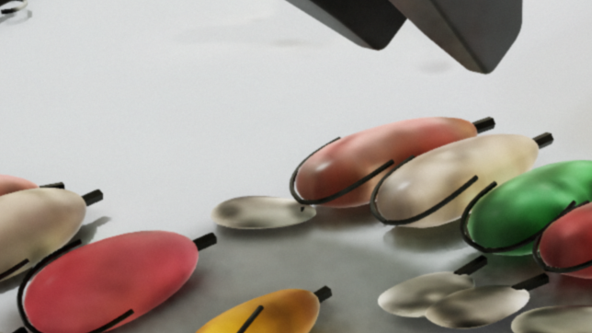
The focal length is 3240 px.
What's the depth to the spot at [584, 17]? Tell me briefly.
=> I'd estimate 61.5 cm.
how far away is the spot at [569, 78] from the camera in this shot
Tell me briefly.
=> The camera is 58.7 cm from the spot at [569, 78].
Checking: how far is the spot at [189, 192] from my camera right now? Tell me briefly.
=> Its depth is about 55.5 cm.
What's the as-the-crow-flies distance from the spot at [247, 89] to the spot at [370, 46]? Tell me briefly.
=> Just about 8.7 cm.
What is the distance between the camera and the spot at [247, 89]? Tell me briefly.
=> 59.7 cm or so.
